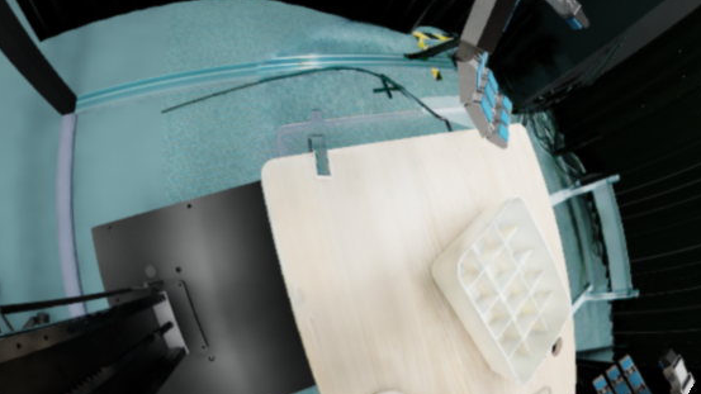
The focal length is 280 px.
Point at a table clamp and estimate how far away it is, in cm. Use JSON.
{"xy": [313, 141], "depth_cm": 41.5}
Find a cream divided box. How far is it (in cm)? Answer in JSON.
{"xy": [502, 308], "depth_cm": 38.0}
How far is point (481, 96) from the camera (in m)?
0.327
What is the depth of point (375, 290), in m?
0.376
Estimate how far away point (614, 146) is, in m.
1.349
